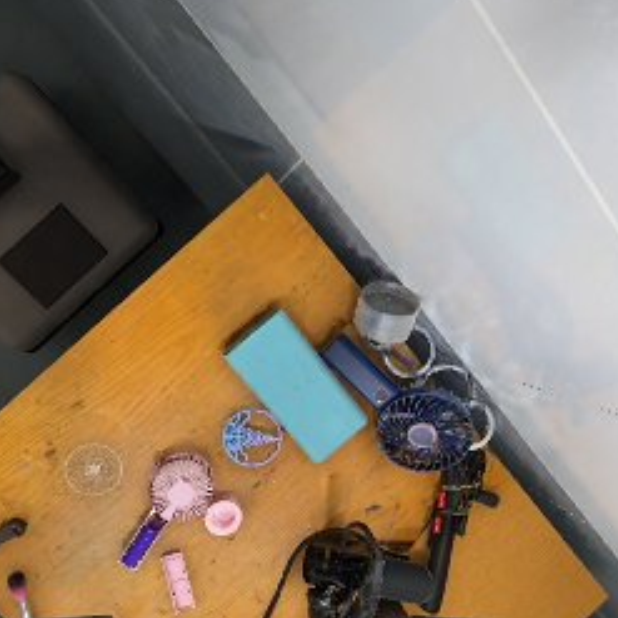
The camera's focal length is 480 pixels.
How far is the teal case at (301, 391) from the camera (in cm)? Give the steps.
Real span ≈ 16.9 cm
Opposite edges: (250, 330), (344, 442)
Span in pixels = √((344 - 250)² + (442 - 330)²) = 146 px
Distance = focal length · real span / span in pixels = 480 · 16.9 / 146 = 55.6 cm
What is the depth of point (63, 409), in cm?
51.8
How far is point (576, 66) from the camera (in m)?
0.192
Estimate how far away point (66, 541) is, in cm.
54.2
